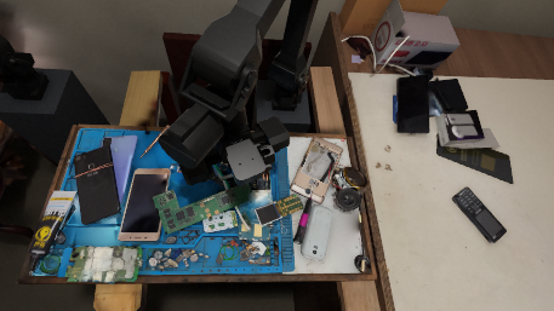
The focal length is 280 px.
> Check which of point (x=544, y=248) and the shielded green circuit board seen at (x=107, y=261) is farther from the camera.
[1] the shielded green circuit board seen at (x=107, y=261)
[2] point (x=544, y=248)
[2] point (x=544, y=248)
> Who's closer to the camera, the white carton seen at (x=439, y=36) or the blue repair mat seen at (x=93, y=137)?
[1] the white carton
[2] the blue repair mat
[2] the blue repair mat
> Tell me the distance from the viewpoint to the rose-gold phone seen at (x=148, y=184).
[1] 58 centimeters
[2] 89 centimeters
[1] 58 centimeters
> If you measured straight from the white carton seen at (x=439, y=36) to the rose-gold phone seen at (x=148, y=184) with a ruler, what would you get?
[1] 180 centimeters
[2] 82 centimeters
[2] 82 centimeters
> Distance of the shielded green circuit board seen at (x=107, y=261) relative to the blue repair mat seen at (x=93, y=137)?
[1] 51 centimeters
[2] 29 centimeters
[3] 16 centimeters
[4] 90 centimeters
[2] 29 centimeters
> What distance is the large green circuit board seen at (x=218, y=205) from the camera at?
[1] 57 centimeters
[2] 158 centimeters
[3] 263 centimeters
[4] 95 centimeters
[1] 57 centimeters
> From where the camera sits, does point (x=129, y=240) lie nearer than point (x=325, y=176)?
[1] Yes
[2] No
[1] Yes
